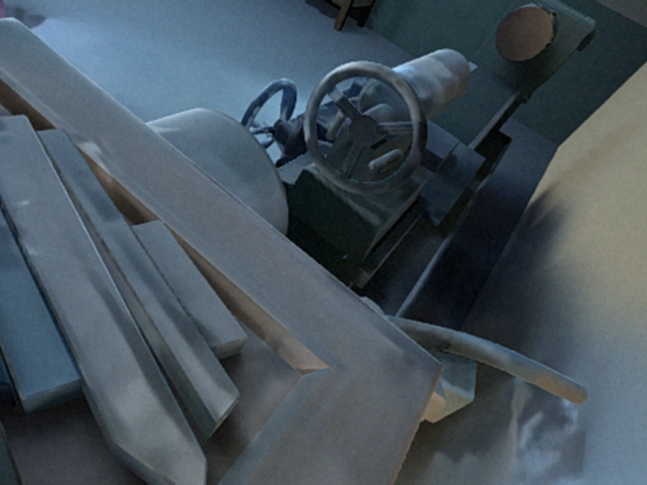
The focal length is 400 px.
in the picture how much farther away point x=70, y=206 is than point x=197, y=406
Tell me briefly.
It's 0.021 metres farther away.
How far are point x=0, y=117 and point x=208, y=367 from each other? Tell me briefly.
My estimate is 0.147 metres.
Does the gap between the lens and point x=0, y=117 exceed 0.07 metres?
yep
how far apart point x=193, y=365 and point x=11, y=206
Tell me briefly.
I get 0.092 metres.
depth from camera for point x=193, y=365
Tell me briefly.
Approximately 0.130 metres.
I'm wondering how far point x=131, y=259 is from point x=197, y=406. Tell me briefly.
Straight line: 0.061 metres.
